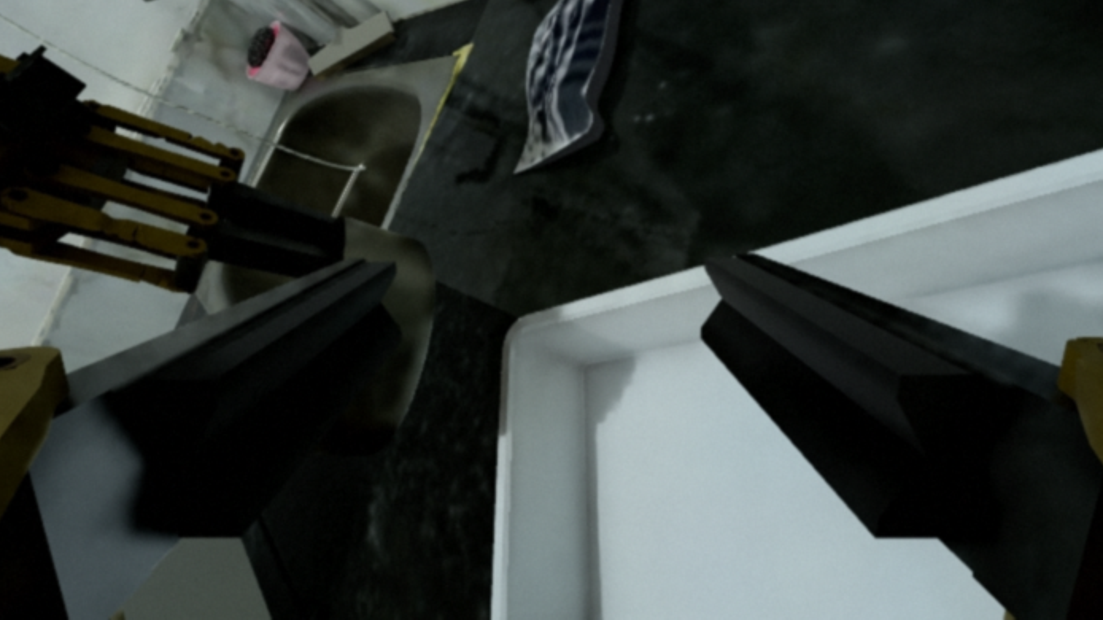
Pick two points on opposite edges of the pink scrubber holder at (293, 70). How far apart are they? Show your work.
Real size ≈ 10.0 cm
Opposite edges: (269, 85), (295, 37)
Apparent size = √((295 - 269)² + (85 - 37)²) = 55 px
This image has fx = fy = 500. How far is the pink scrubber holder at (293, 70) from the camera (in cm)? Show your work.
Distance from the camera = focal length × real size / apparent size = 500 × 10.0 / 55 = 90.9 cm
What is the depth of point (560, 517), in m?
0.258
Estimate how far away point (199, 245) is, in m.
0.224
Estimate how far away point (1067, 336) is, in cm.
17.3
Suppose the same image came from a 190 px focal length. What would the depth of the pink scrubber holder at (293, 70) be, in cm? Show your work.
Distance from the camera = focal length × real size / apparent size = 190 × 10.0 / 55 = 34.5 cm
